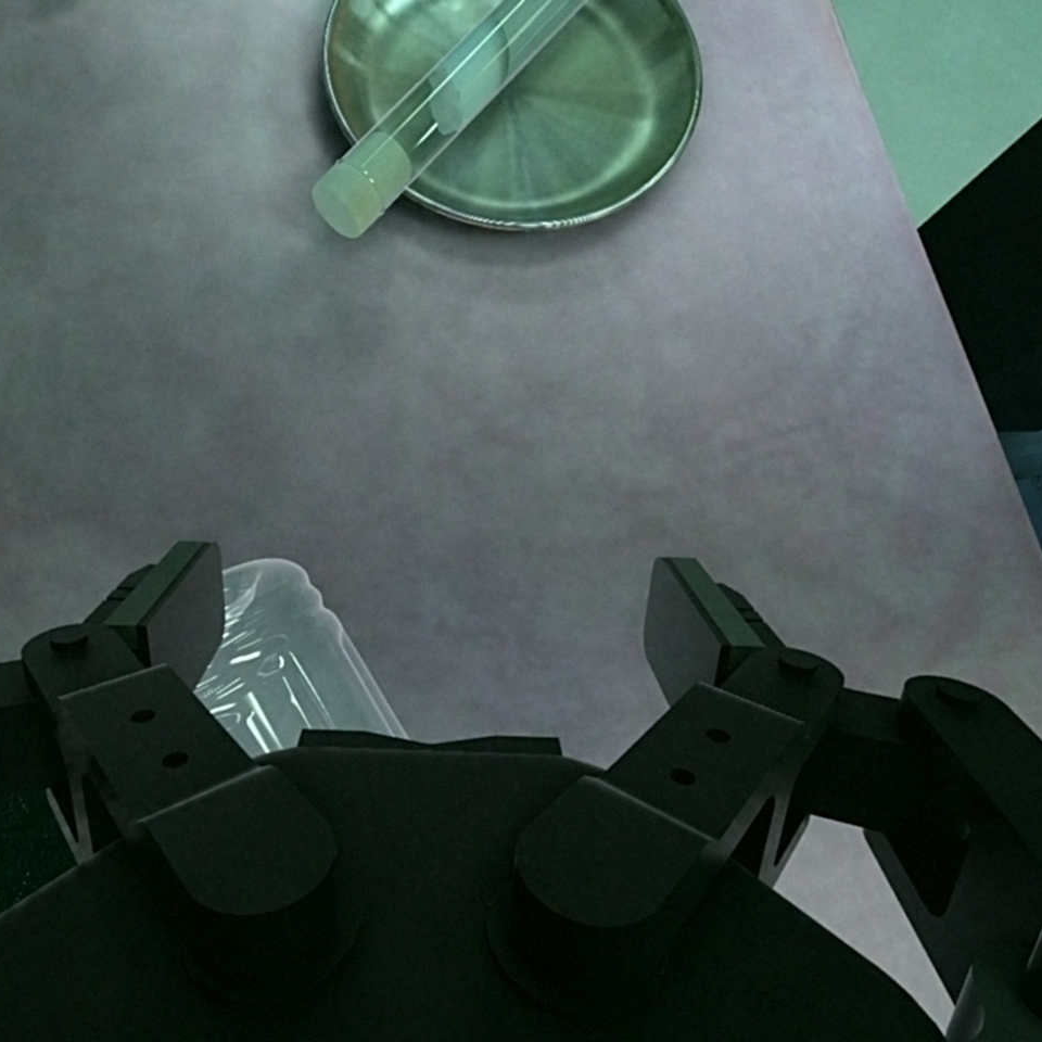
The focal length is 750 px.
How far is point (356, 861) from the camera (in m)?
0.07
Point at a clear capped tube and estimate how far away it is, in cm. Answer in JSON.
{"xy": [437, 124], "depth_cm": 24.2}
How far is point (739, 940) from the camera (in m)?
0.06
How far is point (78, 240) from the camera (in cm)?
25.9
